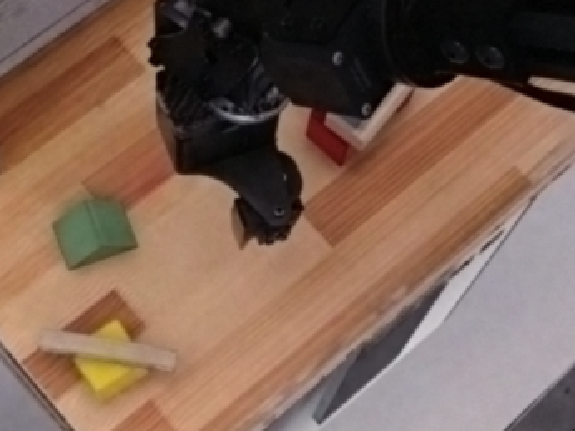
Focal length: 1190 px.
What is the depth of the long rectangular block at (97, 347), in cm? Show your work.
Actual span ≈ 6.9 cm
Edge pixels: (38, 338), (175, 361)
Span in the image = sqrt((175 - 38)^2 + (361 - 338)^2) = 139 px
Depth = focal length * actual span / span in the image = 1190 * 6.9 / 139 = 59.1 cm
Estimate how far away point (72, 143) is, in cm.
66.8
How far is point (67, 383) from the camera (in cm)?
62.8
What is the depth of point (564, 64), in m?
0.33
